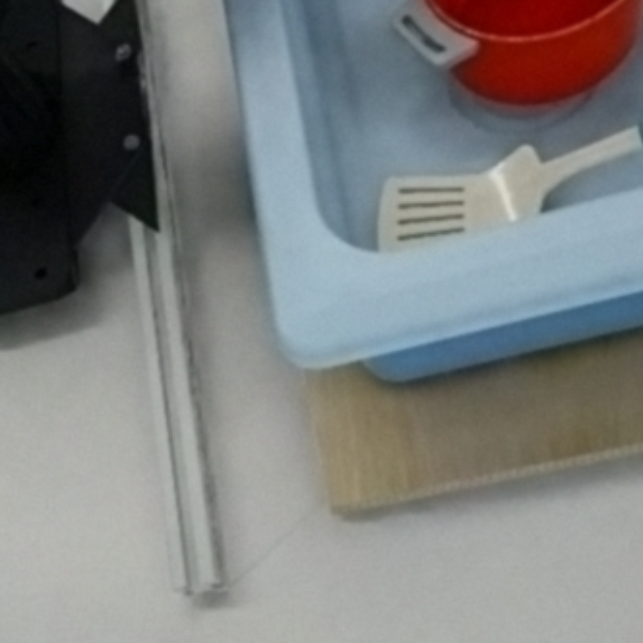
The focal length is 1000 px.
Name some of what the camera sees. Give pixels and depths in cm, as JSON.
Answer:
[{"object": "spatula", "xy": [508, 196], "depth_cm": 40.2}]

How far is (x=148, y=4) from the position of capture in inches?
22.21

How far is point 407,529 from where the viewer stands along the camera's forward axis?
401 mm

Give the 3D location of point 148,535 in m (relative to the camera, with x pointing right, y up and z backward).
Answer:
(-0.075, -0.093, -0.425)

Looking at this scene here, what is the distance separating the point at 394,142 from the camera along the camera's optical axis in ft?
1.438

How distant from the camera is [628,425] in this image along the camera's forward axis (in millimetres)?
388

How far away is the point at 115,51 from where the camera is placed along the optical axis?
0.520 metres

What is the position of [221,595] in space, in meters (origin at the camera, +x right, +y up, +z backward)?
(-0.041, -0.114, -0.405)

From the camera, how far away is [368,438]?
0.409m

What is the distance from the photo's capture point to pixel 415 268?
1.101 feet

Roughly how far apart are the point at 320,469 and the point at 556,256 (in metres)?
0.145

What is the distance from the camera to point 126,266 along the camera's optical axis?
490 millimetres

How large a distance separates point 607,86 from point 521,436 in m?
0.148
